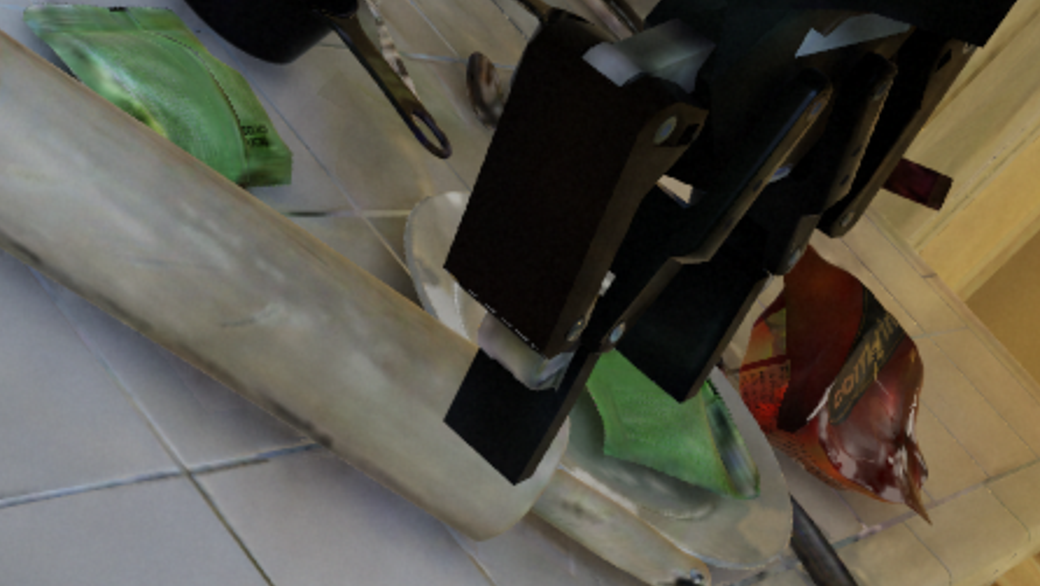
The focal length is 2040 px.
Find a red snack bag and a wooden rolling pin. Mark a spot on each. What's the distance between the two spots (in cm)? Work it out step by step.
Red snack bag: pixel (807, 405), depth ~ 96.2 cm
Wooden rolling pin: pixel (264, 281), depth ~ 66.0 cm
Offset in the image plane ~ 22.4 cm
Depth offset = 96.2 - 66.0 = 30.2 cm
Total distance = sqrt(offset in the image plane**2 + depth offset**2) = sqrt(22.4**2 + 30.2**2) = 37.6 cm
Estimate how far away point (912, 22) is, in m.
0.36
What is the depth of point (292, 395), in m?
0.67
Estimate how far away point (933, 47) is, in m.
0.43
